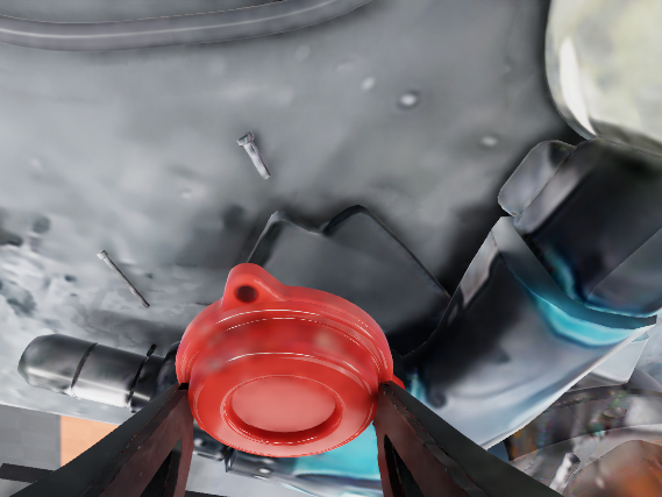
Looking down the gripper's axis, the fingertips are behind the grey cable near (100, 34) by 2.3 inches.
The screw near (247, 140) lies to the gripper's left.
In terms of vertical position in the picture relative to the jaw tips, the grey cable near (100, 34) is further up.
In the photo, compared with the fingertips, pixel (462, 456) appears lower.
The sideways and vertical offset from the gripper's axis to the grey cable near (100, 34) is 2.3 inches left and 3.7 inches up.
